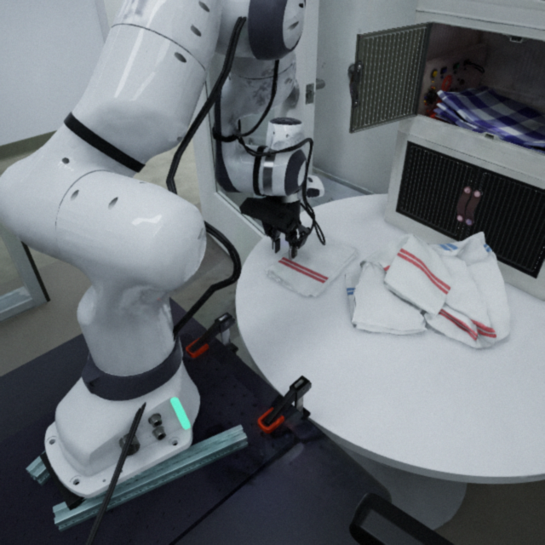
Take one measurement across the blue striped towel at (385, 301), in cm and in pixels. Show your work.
Physical size ≈ 15.3 cm
Edge pixels: (380, 265), (390, 333)
Size in the image = √((390 - 380)² + (333 - 265)²) = 69 px
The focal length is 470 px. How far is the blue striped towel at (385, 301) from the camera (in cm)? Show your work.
Depth = focal length × physical size / size in the image = 470 × 15.3 / 69 = 104.2 cm
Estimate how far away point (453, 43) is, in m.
1.162
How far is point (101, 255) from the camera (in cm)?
44.5
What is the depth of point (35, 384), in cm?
83.7
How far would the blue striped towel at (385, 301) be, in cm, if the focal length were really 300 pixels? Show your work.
Depth = focal length × physical size / size in the image = 300 × 15.3 / 69 = 66.5 cm
